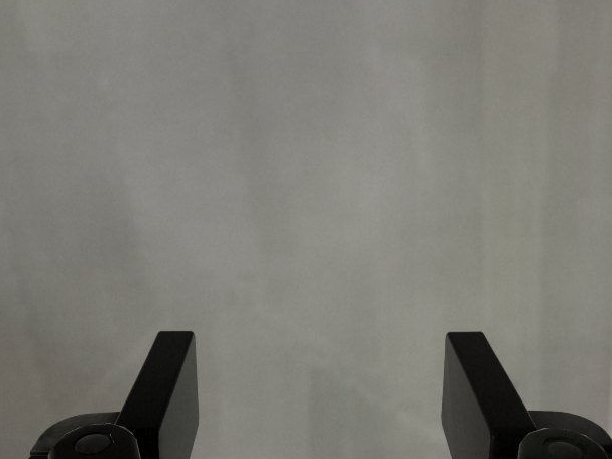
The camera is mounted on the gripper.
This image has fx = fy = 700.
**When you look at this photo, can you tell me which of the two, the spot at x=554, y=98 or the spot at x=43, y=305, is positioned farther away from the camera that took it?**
the spot at x=43, y=305

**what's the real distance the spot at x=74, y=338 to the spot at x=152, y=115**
93 mm

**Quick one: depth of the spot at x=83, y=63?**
230 mm

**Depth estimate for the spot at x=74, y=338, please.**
268 mm

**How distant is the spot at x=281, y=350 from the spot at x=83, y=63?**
126 mm

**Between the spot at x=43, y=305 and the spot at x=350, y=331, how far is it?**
115 mm

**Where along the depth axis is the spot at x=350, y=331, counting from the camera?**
266 mm

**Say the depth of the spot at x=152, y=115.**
237 mm

